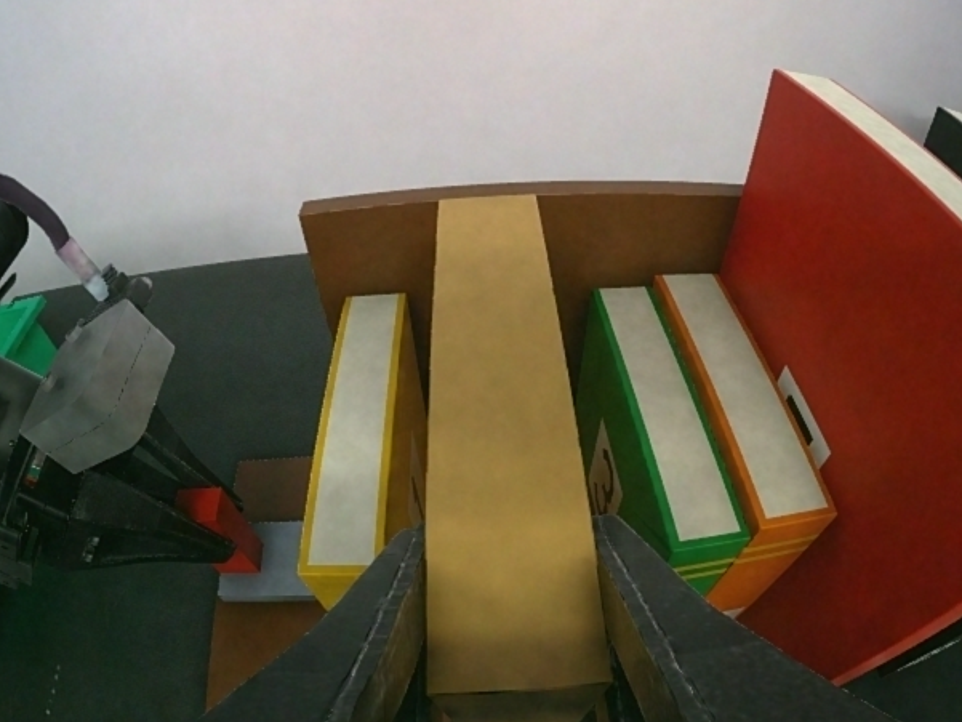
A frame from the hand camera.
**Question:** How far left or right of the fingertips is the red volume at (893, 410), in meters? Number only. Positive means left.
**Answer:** -0.098

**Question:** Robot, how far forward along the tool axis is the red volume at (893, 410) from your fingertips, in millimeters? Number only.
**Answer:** 31

